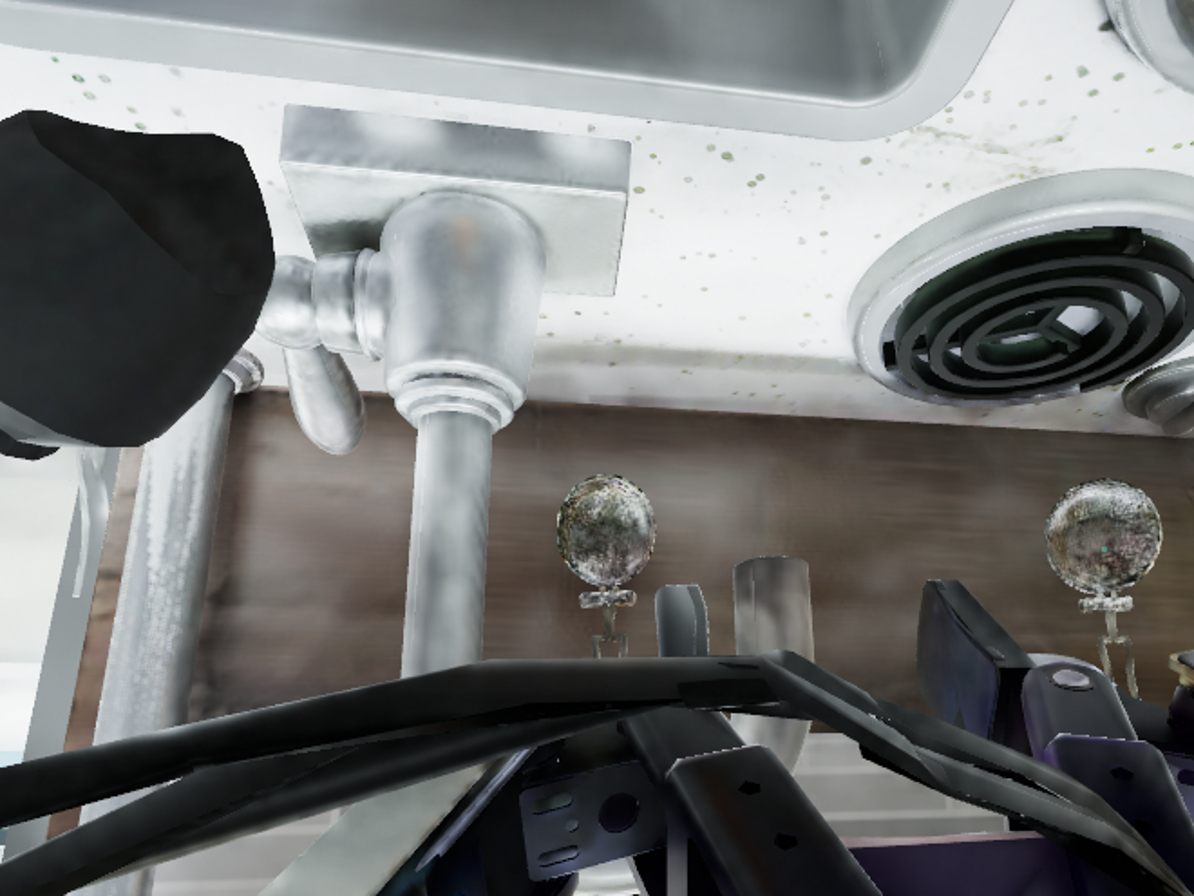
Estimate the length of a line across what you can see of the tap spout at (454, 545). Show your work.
Physical size ≈ 1.9 cm
Edge pixels: (411, 543), (486, 548)
Size in the image = √((486 - 411)² + (548 - 543)²) = 75 px
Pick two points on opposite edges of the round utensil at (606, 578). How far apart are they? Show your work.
Physical size ≈ 5.9 cm
Edge pixels: (606, 474), (606, 640)
Size in the image = 640 - 474 = 166 px
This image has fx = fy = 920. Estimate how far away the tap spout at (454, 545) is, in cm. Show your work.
Depth = focal length × physical size / size in the image = 920 × 1.9 / 75 = 23.3 cm
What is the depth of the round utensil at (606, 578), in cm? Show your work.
Depth = focal length × physical size / size in the image = 920 × 5.9 / 166 = 32.7 cm
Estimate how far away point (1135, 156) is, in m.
0.27
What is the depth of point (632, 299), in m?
0.33
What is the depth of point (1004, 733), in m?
0.14
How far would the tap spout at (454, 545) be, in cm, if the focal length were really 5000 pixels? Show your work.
Depth = focal length × physical size / size in the image = 5000 × 1.9 / 75 = 126.7 cm
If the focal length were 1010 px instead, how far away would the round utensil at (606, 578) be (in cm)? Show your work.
Depth = focal length × physical size / size in the image = 1010 × 5.9 / 166 = 35.9 cm
